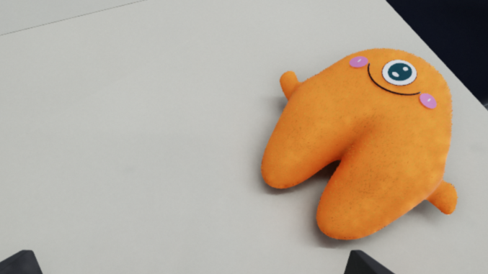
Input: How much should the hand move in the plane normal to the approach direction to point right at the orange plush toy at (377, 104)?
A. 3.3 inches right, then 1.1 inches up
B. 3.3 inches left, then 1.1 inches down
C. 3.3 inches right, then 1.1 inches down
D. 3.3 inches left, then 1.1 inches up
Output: A. 3.3 inches right, then 1.1 inches up
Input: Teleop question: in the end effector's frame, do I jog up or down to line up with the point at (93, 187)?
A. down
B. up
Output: A. down
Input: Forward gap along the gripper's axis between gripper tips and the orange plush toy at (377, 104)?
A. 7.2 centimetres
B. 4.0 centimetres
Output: A. 7.2 centimetres
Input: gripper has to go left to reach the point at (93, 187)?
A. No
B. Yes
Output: B. Yes
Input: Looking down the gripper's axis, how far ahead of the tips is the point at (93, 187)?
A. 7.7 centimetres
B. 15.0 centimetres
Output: A. 7.7 centimetres
